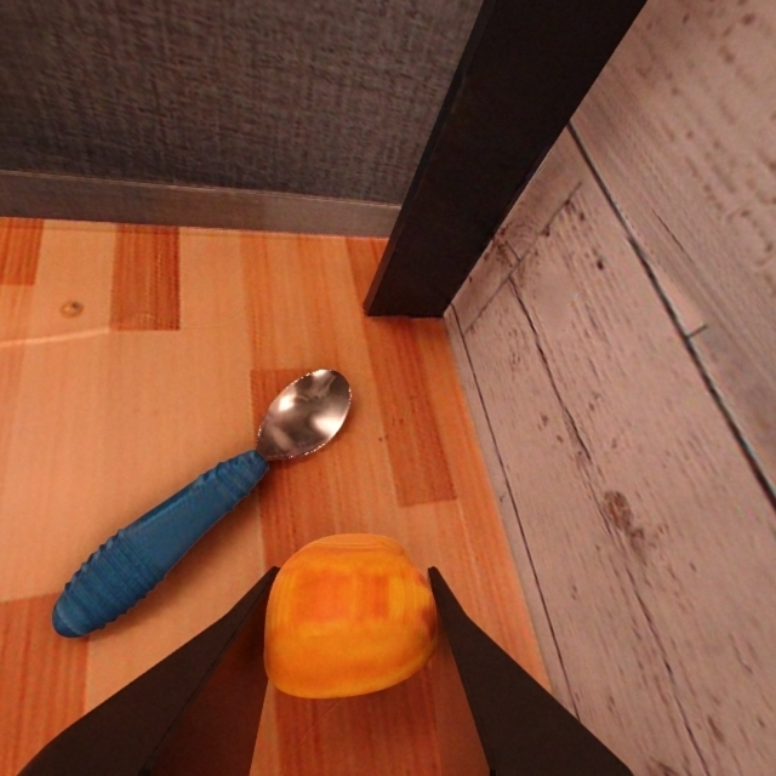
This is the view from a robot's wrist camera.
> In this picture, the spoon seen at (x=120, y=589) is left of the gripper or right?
left
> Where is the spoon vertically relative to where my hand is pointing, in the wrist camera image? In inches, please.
0.3 down
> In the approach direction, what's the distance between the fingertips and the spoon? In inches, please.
0.5
